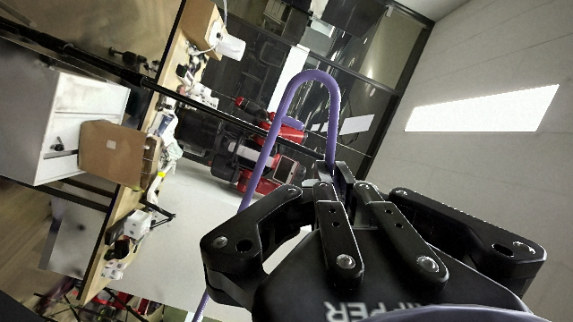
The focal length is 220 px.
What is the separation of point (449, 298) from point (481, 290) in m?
0.012

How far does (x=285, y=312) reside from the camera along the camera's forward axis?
0.062m

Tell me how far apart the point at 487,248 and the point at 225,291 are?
9.8cm

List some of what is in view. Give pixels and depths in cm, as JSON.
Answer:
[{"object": "tall thin pole", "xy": [138, 80], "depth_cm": 54.1}, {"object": "purple coat hanger", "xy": [330, 87], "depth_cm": 14.3}]

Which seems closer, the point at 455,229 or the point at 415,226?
the point at 455,229

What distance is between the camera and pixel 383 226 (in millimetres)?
88

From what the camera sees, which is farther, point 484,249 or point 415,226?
point 415,226

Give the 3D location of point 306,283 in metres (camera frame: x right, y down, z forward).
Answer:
(0.006, 0.039, 0.070)

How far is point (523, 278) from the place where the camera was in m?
0.081

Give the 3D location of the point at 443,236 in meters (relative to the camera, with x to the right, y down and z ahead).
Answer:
(0.077, 0.037, 0.109)

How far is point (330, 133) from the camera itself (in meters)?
0.154

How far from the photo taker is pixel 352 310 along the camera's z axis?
62 millimetres

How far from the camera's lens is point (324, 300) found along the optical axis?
6.5 cm

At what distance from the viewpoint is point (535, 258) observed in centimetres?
7.8

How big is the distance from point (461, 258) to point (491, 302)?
0.137 feet

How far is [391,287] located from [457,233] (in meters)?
0.052

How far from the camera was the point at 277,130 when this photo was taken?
0.505ft

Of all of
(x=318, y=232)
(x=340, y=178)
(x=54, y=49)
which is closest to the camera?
(x=318, y=232)
